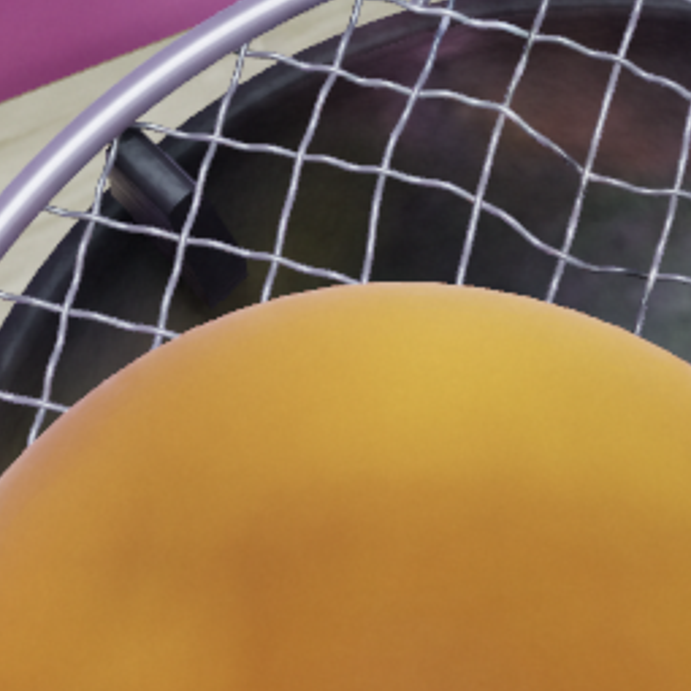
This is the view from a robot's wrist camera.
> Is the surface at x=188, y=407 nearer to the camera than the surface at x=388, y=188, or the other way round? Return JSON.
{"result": "surface at x=188, y=407"}
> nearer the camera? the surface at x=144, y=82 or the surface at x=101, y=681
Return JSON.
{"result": "surface at x=101, y=681"}
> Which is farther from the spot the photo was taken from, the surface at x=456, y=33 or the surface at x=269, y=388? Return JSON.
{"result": "surface at x=456, y=33"}
